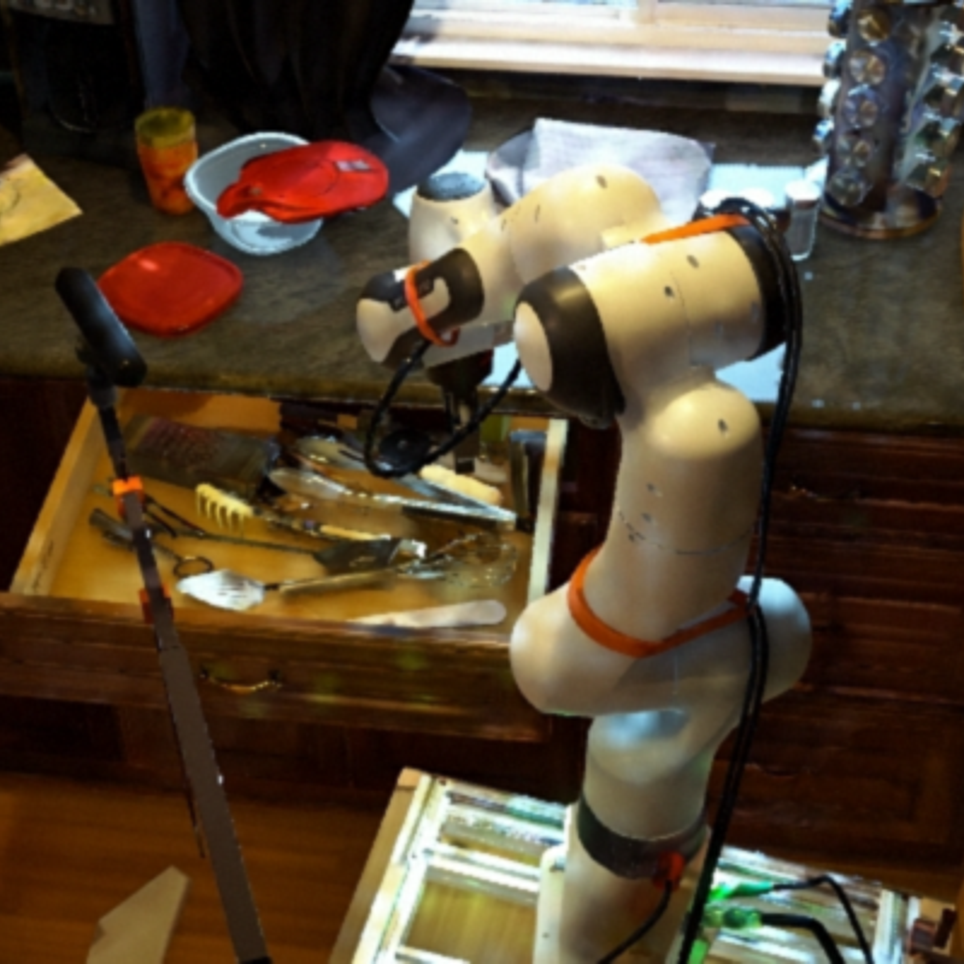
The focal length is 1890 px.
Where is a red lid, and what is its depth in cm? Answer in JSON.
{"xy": [179, 285], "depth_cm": 234.2}
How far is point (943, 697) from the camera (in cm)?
246.4
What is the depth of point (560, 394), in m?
1.381
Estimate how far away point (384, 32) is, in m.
2.525
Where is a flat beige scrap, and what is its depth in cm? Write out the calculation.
Pixel: (145, 912)
Endpoints: (114, 908), (175, 931)
Span in the image = √((175 - 114)² + (931 - 908)²) = 65 px
True span ≈ 10.1 cm
Depth = focal length × true span / span in the image = 1890 × 10.1 / 65 = 293.7 cm
